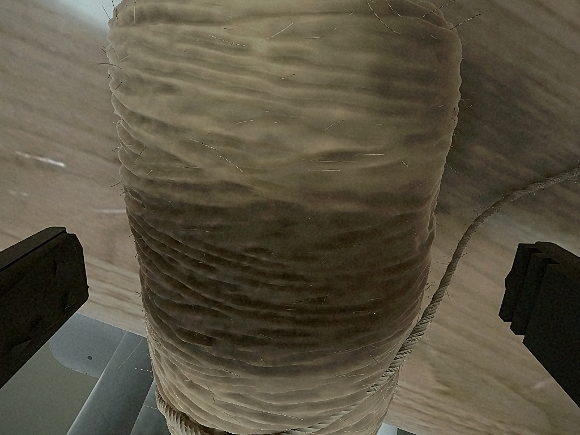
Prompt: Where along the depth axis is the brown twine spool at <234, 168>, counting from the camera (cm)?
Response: Close to 4.9 centimetres.

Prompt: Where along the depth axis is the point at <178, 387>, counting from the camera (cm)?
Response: Close to 7.4 centimetres.

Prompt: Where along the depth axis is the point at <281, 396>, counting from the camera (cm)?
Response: Close to 6.7 centimetres.

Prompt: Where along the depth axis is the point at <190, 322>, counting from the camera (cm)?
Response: Close to 6.2 centimetres.

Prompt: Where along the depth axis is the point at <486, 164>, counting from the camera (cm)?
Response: Close to 11.6 centimetres.

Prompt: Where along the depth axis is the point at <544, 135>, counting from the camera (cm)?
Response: Close to 11.2 centimetres.

